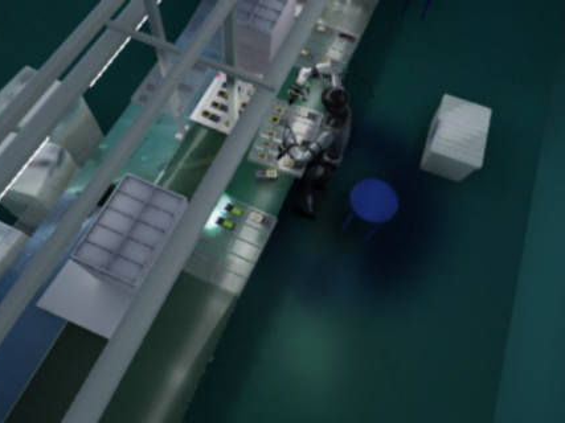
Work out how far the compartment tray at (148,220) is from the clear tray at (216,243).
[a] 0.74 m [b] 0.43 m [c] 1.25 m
[b]
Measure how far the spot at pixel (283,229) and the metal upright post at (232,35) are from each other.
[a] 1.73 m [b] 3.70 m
[a]
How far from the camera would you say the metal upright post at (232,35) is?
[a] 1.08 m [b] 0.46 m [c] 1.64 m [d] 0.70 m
[c]
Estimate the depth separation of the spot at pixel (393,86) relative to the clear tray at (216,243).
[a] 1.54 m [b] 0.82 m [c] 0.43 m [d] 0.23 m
[a]
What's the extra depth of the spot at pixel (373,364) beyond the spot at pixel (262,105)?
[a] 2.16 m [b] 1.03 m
[b]
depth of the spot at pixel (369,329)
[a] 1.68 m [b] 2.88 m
[b]
